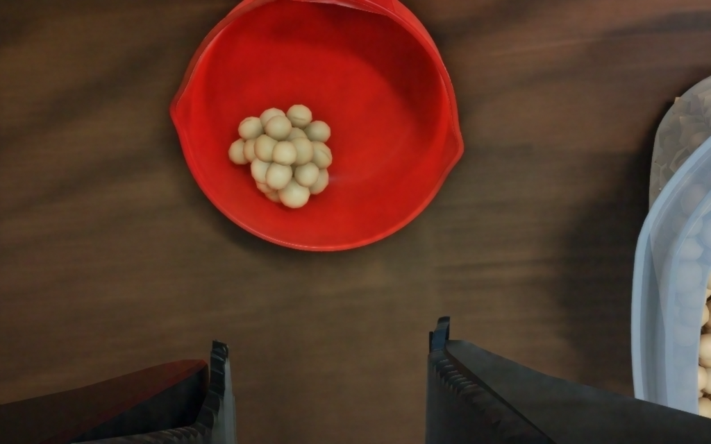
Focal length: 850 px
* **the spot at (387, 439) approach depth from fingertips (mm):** 133
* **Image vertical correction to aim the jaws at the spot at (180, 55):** up
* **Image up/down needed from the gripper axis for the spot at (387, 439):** down
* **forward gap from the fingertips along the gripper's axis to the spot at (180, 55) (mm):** 117
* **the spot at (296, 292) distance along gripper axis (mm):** 126
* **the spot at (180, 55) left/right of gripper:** left
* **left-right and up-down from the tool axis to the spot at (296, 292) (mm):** left 14, down 43
